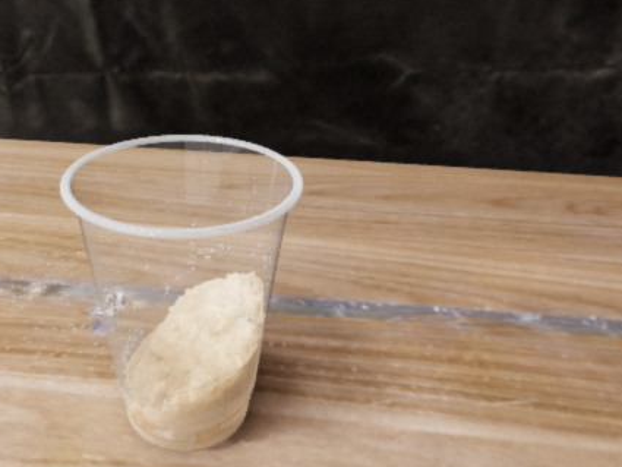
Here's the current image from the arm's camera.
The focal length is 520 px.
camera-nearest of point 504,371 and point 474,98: Point 504,371.
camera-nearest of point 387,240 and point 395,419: Point 395,419.
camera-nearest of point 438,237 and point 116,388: Point 116,388.
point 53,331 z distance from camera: 29.2 centimeters.
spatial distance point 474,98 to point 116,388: 46.8 centimeters.
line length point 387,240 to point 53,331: 25.3 centimeters.
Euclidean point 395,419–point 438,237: 19.7 centimeters.
